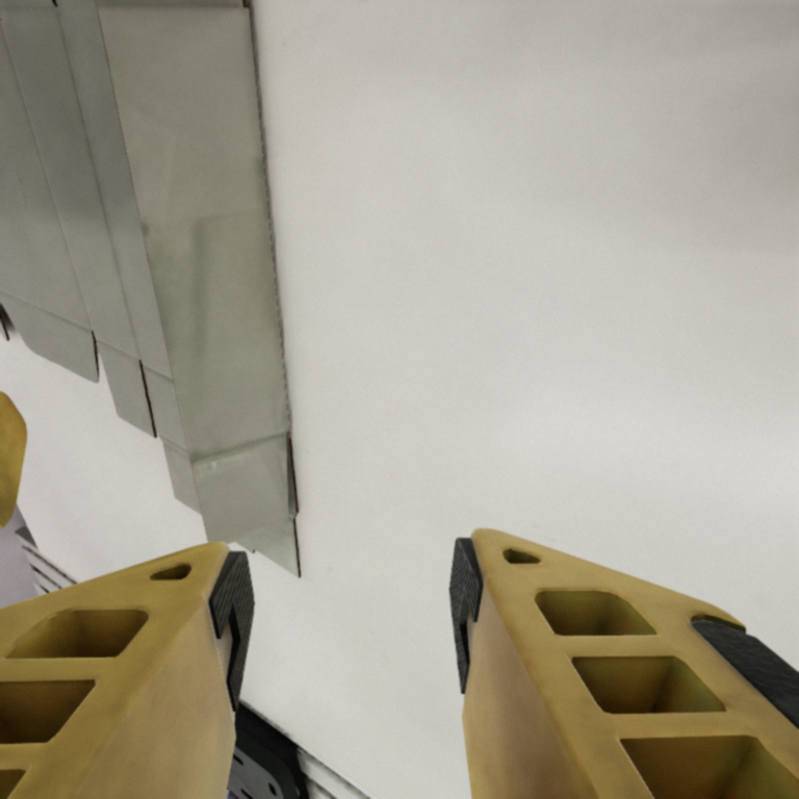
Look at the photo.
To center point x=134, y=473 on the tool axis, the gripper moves 0.141 metres to the left and 0.154 metres down.
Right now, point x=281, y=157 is 0.137 metres from the gripper tips.
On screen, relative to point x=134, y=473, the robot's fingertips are lower.
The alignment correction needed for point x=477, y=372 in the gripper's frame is 0.032 metres to the right and 0.014 metres down.
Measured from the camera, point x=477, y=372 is 0.174 metres away.
